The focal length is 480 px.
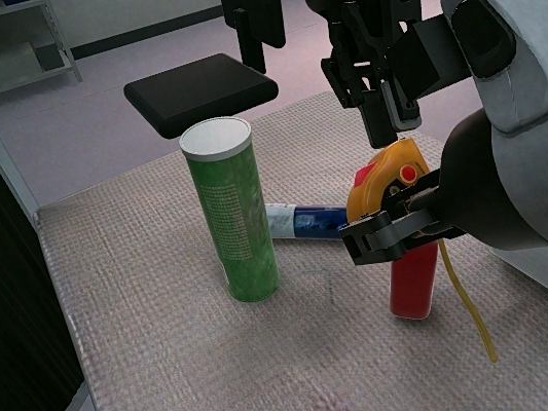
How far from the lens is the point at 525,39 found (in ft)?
0.53

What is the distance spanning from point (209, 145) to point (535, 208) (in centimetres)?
31.3

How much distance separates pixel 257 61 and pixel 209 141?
1.38 metres

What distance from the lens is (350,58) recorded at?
382 millimetres

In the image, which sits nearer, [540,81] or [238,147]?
[540,81]

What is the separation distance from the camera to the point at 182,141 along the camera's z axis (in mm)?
453

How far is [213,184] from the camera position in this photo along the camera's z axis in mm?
449

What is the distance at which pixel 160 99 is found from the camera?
5.310 feet

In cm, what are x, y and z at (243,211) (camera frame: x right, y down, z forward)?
(-3.1, 0.6, 47.3)

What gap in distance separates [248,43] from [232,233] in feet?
4.43

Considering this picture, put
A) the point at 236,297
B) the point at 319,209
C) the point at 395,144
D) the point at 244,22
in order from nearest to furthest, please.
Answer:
the point at 395,144
the point at 236,297
the point at 319,209
the point at 244,22

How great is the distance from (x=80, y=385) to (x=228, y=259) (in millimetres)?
871

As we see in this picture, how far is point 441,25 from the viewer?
0.638 ft

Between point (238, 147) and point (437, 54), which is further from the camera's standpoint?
point (238, 147)

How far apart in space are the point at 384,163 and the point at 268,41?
1.36 meters

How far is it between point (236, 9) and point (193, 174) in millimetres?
1375

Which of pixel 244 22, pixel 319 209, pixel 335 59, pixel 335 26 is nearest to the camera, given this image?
pixel 335 26

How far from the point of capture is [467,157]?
0.21m

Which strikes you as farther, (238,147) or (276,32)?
(276,32)

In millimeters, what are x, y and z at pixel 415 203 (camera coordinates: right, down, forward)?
(75, -1, 249)

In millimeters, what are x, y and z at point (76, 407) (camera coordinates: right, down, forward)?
(-467, 478, 1140)

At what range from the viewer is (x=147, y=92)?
5.495ft

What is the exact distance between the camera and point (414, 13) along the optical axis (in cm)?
31.9
